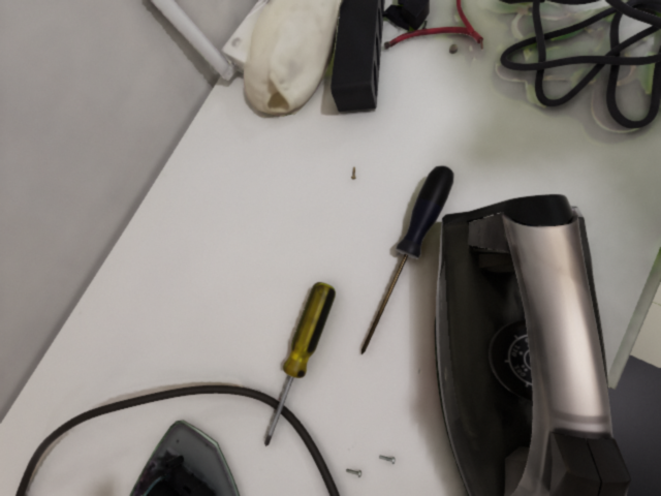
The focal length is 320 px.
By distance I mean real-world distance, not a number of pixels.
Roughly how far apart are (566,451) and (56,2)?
0.487 m

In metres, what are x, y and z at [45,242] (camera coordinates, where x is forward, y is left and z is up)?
(0.358, 0.316, 0.006)

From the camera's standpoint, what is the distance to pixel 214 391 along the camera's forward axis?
30.3 cm

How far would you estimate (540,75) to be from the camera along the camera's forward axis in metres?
0.309

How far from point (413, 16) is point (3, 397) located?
0.655 meters

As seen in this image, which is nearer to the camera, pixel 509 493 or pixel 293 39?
pixel 509 493

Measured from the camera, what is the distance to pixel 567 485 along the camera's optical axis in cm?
14.0

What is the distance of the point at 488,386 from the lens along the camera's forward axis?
220 mm

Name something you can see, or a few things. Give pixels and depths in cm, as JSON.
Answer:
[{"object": "black tangled cord", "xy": [631, 12], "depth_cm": 28.6}, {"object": "black power cord", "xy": [242, 393], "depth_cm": 30.5}, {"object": "yellow handled screwdriver", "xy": [314, 316], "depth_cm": 29.6}, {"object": "black power strip", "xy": [354, 61], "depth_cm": 34.0}, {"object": "white plate", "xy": [242, 40], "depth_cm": 41.3}, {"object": "dark handled screwdriver", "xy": [433, 205], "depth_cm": 29.3}]

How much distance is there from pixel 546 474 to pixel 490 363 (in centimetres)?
7.3

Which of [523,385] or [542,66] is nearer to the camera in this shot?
[523,385]

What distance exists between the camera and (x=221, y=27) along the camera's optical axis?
16.96 inches

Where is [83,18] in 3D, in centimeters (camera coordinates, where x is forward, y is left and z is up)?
(30.7, 23.6, 21.9)

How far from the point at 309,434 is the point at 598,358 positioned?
23.2 centimetres

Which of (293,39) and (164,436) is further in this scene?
(293,39)

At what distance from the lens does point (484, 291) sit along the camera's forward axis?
0.763ft

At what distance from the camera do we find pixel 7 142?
29.8 cm

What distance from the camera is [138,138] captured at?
398 mm
